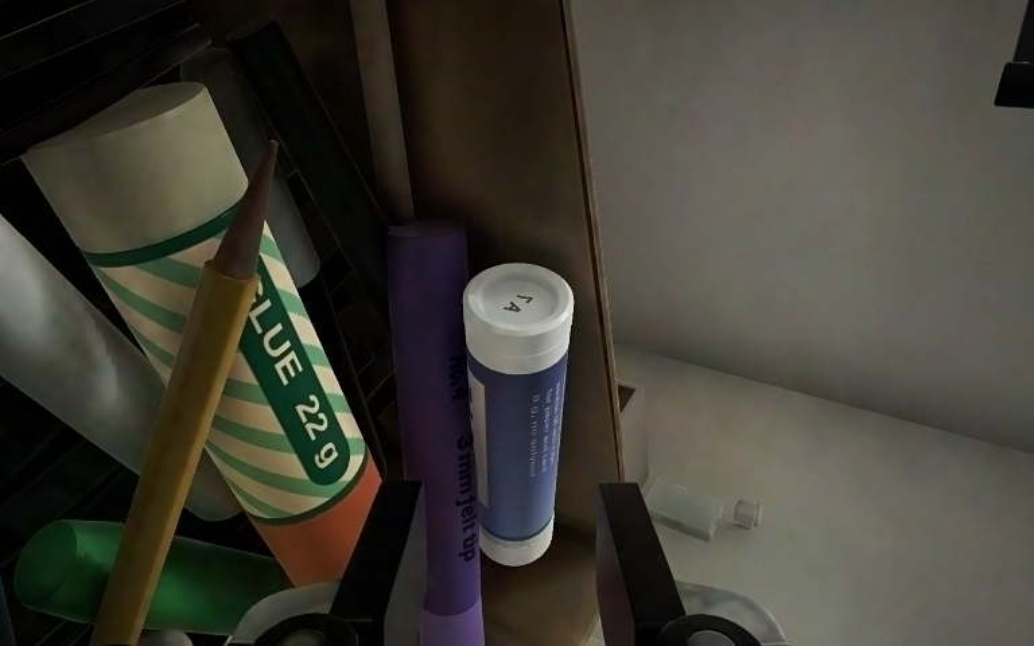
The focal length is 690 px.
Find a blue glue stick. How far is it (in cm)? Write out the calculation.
Location: (519, 494)
Endpoints: (470, 414), (562, 414)
Size in the image = 562 − 470 = 92 px
Actual size ≈ 2.1 cm
Depth = focal length × actual size / size in the image = 690 × 2.1 / 92 = 15.8 cm
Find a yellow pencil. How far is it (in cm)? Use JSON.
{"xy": [166, 448], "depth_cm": 10.2}
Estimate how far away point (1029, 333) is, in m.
1.405
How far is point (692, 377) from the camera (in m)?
1.935
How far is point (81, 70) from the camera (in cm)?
13.7
